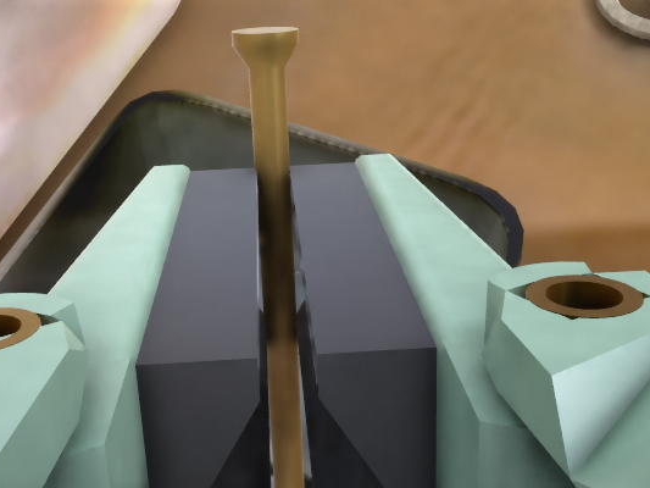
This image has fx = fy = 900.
If I drew a straight line from the brass screw at (267,140) to the point at (157,6), how long would it be?

About 148 mm.

I need to know which is nearer the camera, the point at (157,6) or the brass screw at (267,140).

The brass screw at (267,140).

What distance separates the point at (512,149) from the camera?

About 223 mm.

Please report the distance between the lens and the point at (489,14).

About 251 mm.

Guess how far the point at (234,156) is from the lens.

About 179 mm.

How far away does the point at (549,255) sit from the point where this was shot?

About 205 mm.

What's the distance to the point at (7,189) from the camera position?

About 195 mm.

